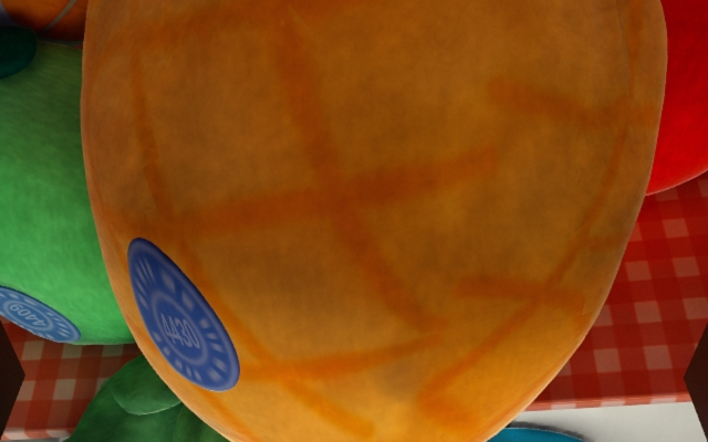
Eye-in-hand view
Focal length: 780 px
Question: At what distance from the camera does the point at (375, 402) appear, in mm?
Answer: 88 mm.

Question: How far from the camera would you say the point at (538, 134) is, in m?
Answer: 0.078 m.

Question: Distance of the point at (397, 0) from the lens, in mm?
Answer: 74 mm.

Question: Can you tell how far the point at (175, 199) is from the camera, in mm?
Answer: 80 mm.

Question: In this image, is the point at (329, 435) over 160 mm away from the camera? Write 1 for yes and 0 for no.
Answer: 0

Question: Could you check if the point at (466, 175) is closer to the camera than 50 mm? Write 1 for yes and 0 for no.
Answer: 0

